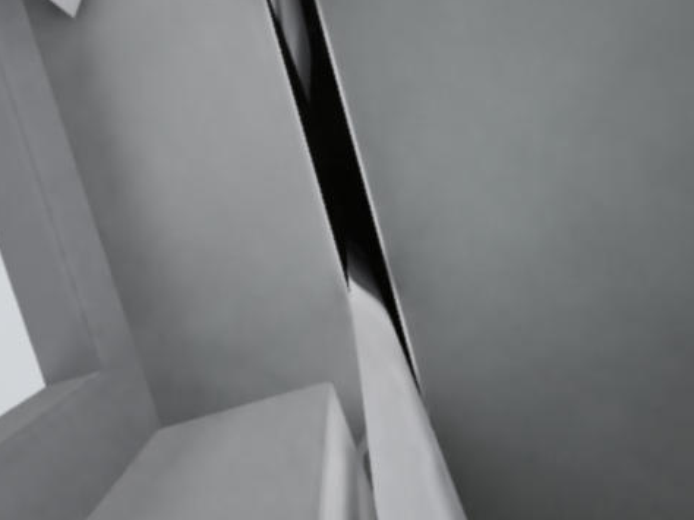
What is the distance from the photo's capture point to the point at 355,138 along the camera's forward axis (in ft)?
1.130

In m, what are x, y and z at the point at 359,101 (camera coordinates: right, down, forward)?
(0.008, -0.096, 0.339)

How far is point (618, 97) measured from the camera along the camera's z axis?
34.0 centimetres

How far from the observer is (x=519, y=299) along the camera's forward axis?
1.159 feet

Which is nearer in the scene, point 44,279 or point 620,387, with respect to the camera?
point 44,279

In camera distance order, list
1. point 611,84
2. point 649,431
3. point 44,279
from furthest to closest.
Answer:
1. point 649,431
2. point 611,84
3. point 44,279

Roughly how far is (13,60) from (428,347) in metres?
0.278

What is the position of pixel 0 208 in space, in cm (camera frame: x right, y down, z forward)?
(-16.8, -2.5, 27.0)

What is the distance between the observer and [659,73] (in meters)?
0.338

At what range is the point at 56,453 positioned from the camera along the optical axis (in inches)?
8.88

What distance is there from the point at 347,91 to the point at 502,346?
0.186 metres

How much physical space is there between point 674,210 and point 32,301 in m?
0.368

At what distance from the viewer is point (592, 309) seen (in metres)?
0.354

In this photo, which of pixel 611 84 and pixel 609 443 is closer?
pixel 611 84

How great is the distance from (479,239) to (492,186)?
0.033m

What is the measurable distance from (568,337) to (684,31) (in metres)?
0.198

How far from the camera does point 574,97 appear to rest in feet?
1.113

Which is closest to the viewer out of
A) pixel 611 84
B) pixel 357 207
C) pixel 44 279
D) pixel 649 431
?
pixel 44 279

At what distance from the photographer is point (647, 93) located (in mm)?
339

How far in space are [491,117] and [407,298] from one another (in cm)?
12.2

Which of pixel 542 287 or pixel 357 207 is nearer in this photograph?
pixel 542 287

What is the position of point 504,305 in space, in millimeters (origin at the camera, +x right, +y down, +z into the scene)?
(99, 29, 354)

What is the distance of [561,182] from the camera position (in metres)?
0.345
